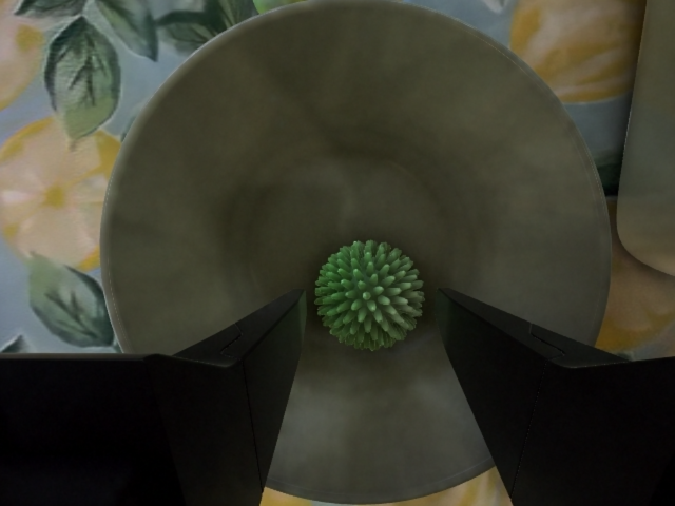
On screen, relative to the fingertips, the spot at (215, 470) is lower.
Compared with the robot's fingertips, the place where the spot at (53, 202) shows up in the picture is higher.
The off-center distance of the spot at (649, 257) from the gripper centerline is 13.5cm to the right.
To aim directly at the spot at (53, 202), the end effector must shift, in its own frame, up.
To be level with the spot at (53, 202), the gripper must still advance 4.8cm.
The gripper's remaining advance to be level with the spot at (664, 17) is 7.5cm.
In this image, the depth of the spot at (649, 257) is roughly 14.2cm.
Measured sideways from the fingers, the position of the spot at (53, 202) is 15.5cm to the left.
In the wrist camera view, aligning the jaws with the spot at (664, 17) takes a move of 13.8cm to the right and 11.0cm up.
